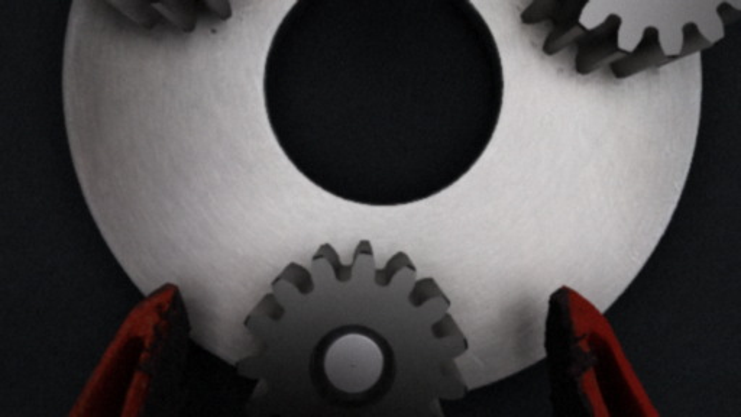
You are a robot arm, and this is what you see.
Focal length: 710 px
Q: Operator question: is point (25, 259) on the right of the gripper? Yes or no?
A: No.
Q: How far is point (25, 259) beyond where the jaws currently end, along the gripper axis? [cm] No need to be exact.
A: 3 cm.
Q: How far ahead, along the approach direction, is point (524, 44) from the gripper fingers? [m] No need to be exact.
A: 0.06 m.
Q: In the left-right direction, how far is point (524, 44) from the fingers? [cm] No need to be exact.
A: 3 cm to the right.
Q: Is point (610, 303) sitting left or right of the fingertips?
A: Right.
